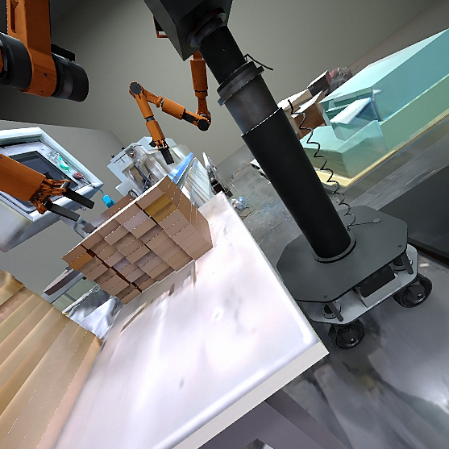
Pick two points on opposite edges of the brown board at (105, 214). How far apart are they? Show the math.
Actual size ≈ 18.0 cm
Opposite edges: (84, 231), (132, 195)
Apparent size = √((132 - 84)² + (231 - 195)²) = 60 px
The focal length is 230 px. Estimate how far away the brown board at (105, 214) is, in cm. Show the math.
Distance from the camera = focal length × actual size / apparent size = 230 × 18.0 / 60 = 69.0 cm
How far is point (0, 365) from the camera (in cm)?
28.2
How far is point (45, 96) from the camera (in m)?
0.37
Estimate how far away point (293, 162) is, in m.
0.74
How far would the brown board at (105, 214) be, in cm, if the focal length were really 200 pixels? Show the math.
Distance from the camera = focal length × actual size / apparent size = 200 × 18.0 / 60 = 60.0 cm
